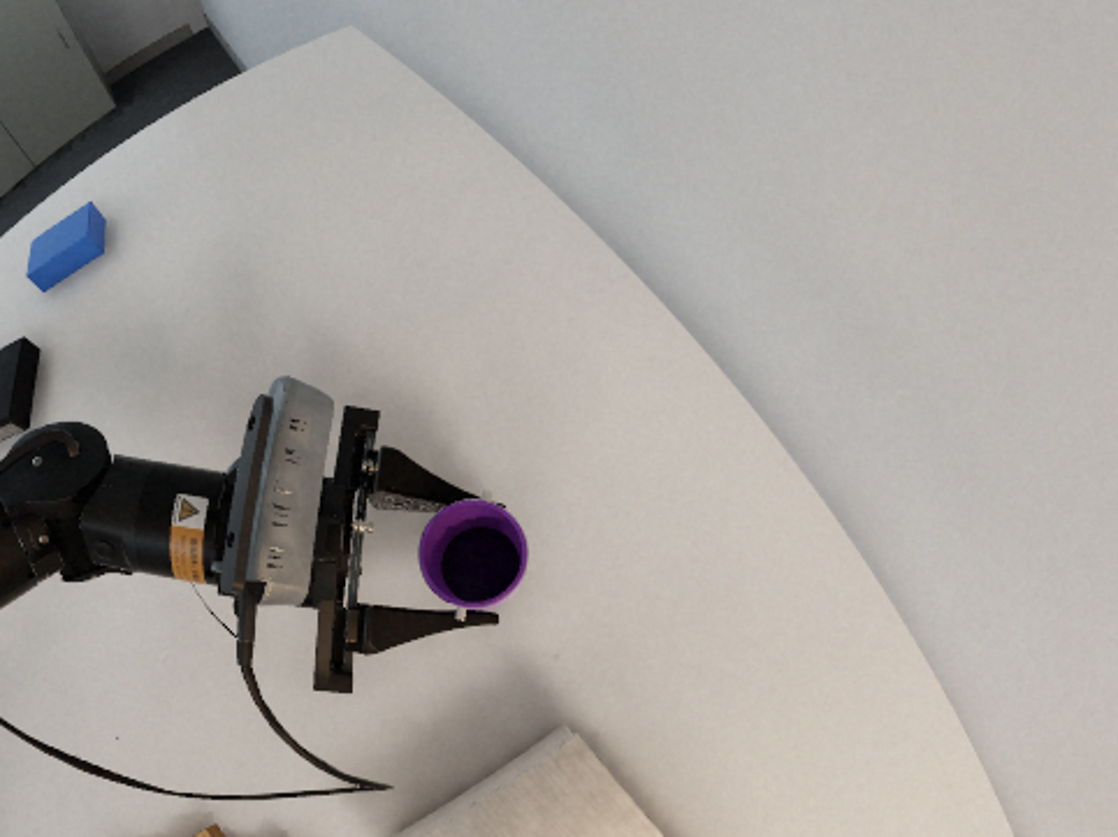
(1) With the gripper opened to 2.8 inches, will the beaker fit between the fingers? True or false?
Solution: True
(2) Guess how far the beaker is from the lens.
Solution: About 12.0 inches
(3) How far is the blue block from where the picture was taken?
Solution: About 16.1 inches
